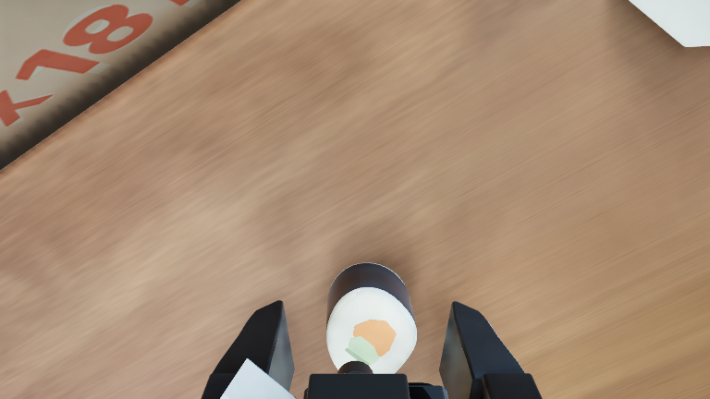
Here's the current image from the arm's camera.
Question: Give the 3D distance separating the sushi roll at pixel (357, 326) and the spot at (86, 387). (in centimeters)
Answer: 12.4

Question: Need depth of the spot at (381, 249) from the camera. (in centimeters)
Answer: 18.8

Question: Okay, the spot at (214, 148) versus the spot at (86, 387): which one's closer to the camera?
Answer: spot at (214, 148)

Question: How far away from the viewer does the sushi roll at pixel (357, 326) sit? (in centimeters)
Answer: 16.6

